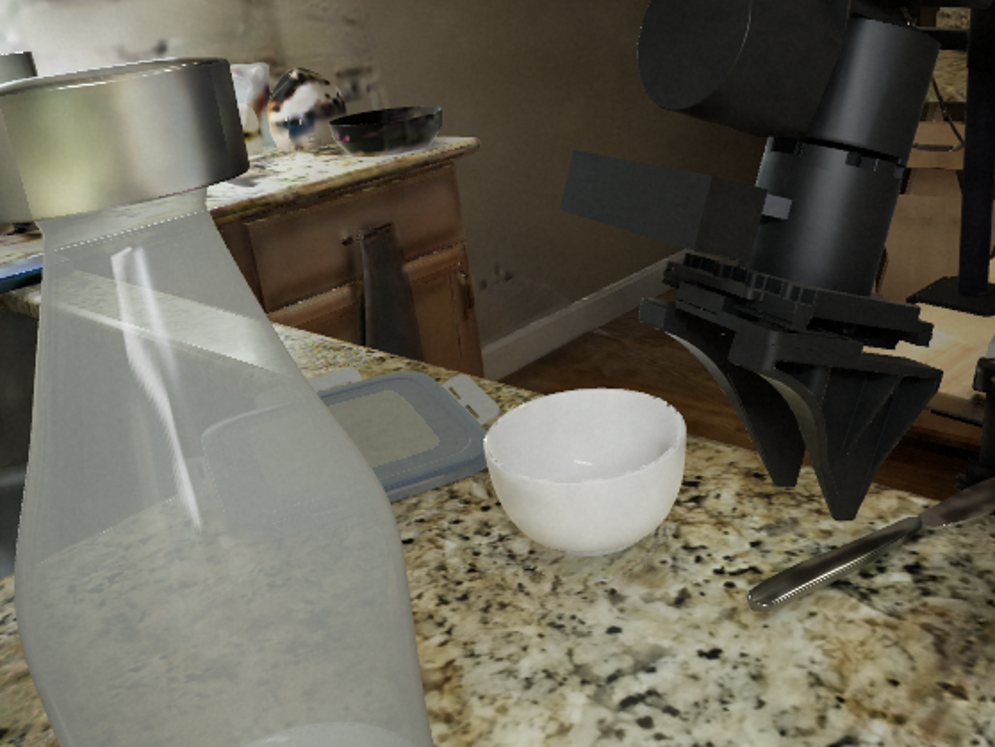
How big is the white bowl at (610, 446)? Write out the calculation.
Real size ≈ 9.8 cm
Edge pixels: (490, 472), (682, 472)
Size in pixels = 682 − 490 = 192 px
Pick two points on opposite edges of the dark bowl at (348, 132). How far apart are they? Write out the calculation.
Real size ≈ 20.8 cm
Edge pixels: (335, 139), (442, 124)
Size in pixels = √((442 − 335)² + (139 − 124)²) = 108 px
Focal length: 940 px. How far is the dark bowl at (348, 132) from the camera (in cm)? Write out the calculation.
Depth = focal length × real size ÷ size in pixels = 940 × 20.8 ÷ 108 = 181.0 cm
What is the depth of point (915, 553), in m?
0.464
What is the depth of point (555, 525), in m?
0.465
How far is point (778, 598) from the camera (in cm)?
43.1
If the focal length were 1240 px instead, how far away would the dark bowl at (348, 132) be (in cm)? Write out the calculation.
Depth = focal length × real size ÷ size in pixels = 1240 × 20.8 ÷ 108 = 238.8 cm
